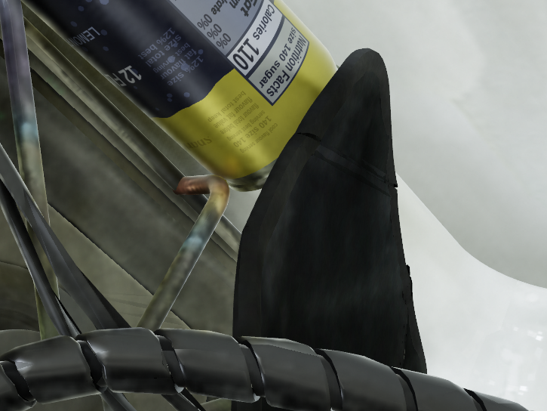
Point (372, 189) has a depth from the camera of 31.2 cm.
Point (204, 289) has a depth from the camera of 36.5 cm.
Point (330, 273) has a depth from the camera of 28.0 cm.
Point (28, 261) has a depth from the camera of 16.4 cm.
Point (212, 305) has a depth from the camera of 36.8 cm.
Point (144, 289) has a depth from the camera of 35.5 cm.
